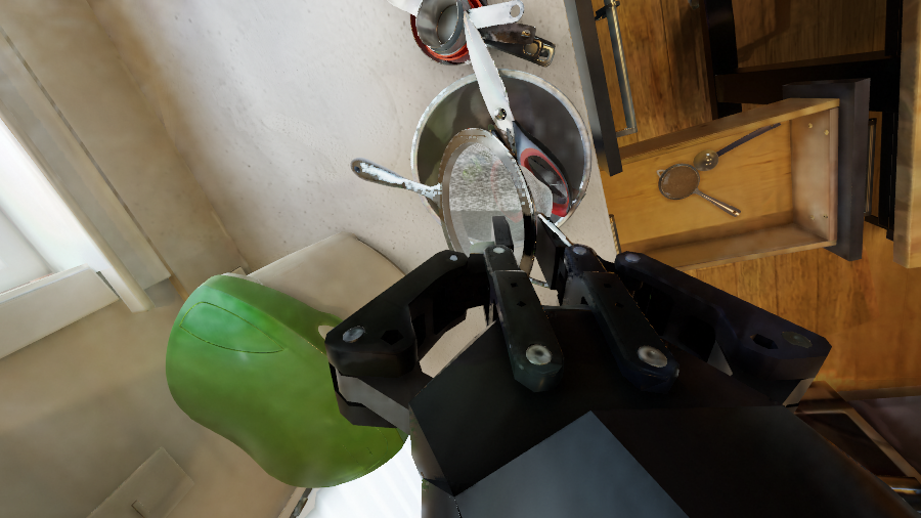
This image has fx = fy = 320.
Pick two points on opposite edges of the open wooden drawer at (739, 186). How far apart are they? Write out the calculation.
Real size ≈ 28.3 cm
Edge pixels: (735, 113), (744, 260)
Apparent size = √((744 − 735)² + (260 − 113)²) = 147 px
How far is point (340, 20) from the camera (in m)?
0.398
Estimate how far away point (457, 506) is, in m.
0.043
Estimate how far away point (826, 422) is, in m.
1.220
